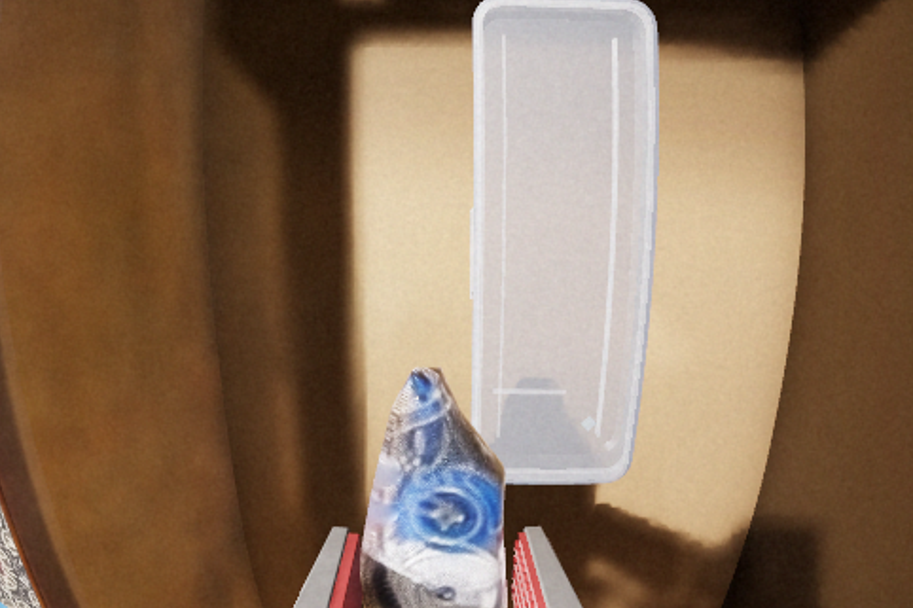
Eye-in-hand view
> How far is the clear plastic box at pixel (586, 343) from my fingertips?
7.5 centimetres
